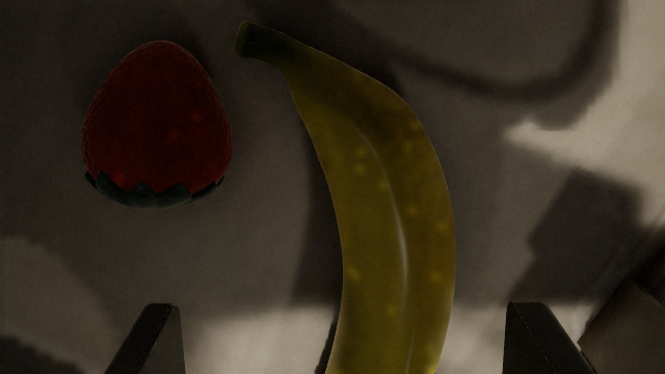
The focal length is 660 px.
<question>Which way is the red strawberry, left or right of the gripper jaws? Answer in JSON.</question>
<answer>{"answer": "left"}</answer>
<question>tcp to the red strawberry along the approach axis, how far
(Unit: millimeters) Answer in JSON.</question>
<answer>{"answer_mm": 57}</answer>
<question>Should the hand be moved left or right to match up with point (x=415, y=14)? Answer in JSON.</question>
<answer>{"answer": "right"}</answer>
